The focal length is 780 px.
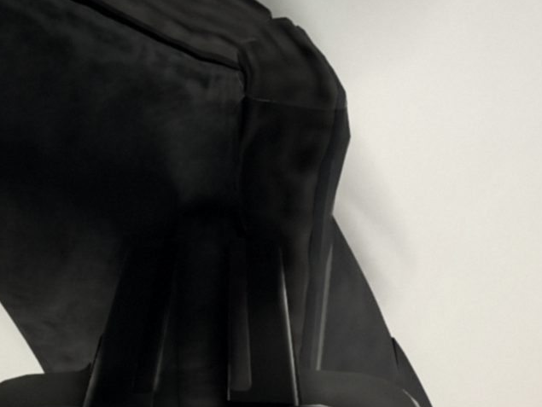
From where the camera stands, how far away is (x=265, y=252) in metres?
0.10

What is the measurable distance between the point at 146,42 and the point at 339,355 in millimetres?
60

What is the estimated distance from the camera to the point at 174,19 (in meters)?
0.10

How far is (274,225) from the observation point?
0.348 feet

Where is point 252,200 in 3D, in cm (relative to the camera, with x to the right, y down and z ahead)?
(-0.3, 0.0, 10.7)

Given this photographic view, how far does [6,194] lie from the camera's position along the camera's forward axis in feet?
0.33

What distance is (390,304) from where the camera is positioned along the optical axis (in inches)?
8.32

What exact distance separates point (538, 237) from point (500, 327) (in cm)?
3.2

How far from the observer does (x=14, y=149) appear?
0.315 ft

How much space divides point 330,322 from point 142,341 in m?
0.05

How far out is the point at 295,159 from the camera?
0.10 meters

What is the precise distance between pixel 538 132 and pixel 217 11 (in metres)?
0.11

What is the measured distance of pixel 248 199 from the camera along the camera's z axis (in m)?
0.11

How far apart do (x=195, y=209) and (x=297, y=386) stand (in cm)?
3.7

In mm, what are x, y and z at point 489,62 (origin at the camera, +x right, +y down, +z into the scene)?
(48, -31, 171)

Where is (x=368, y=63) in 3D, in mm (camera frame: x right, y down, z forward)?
(21, -30, 167)

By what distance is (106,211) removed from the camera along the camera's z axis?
4.08 inches

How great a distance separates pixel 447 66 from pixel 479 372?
10.3cm
